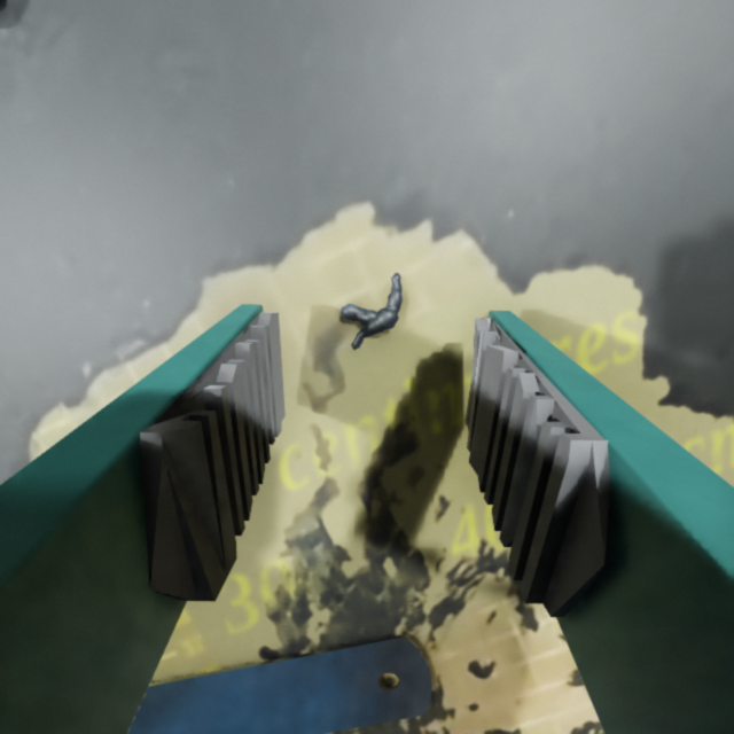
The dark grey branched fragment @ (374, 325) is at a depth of 9.1 cm.
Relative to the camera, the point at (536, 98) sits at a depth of 8.5 cm.
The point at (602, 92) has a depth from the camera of 8.5 cm.
